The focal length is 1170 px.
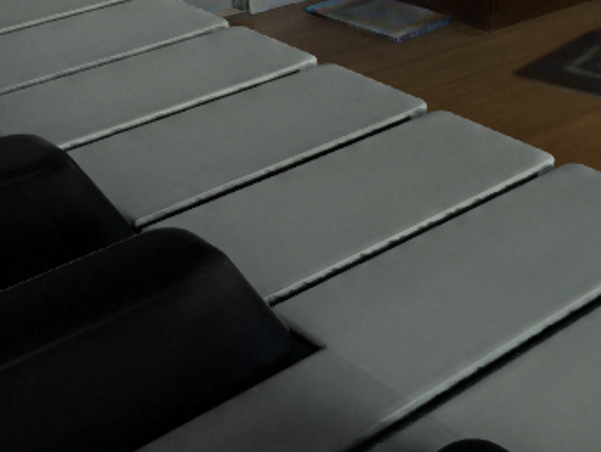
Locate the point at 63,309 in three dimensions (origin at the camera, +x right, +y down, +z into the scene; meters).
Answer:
(-0.020, 0.007, 0.103)

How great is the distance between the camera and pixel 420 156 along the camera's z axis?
150 mm

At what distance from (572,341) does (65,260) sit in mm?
55

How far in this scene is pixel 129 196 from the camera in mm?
145

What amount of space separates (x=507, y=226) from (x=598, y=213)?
0.011 m

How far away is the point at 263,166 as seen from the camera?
15.0cm

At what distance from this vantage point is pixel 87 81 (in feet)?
0.584

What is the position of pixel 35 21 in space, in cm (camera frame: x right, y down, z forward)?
(-4.4, -3.4, 20.3)

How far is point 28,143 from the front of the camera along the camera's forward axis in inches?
5.15

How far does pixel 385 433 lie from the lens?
105mm

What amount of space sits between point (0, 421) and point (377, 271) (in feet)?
0.142

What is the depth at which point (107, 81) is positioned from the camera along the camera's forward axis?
0.178 metres

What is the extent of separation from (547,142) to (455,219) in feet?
6.232

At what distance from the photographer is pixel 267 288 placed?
4.93 inches

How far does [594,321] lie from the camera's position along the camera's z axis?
11.5 cm

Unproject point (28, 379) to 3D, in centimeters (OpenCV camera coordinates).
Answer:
(-2.1, 1.2, 9.9)
